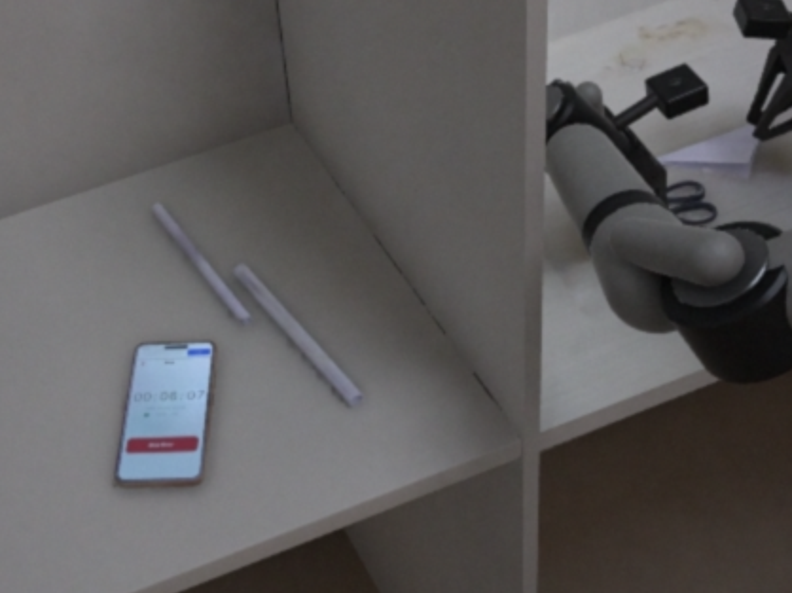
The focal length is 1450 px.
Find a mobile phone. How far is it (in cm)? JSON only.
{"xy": [152, 446], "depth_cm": 128.1}
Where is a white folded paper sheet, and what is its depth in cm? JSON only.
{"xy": [726, 160], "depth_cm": 146.6}
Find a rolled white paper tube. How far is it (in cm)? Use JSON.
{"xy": [317, 359], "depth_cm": 133.3}
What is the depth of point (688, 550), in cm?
200.1
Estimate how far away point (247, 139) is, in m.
1.619
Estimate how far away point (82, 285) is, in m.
1.468
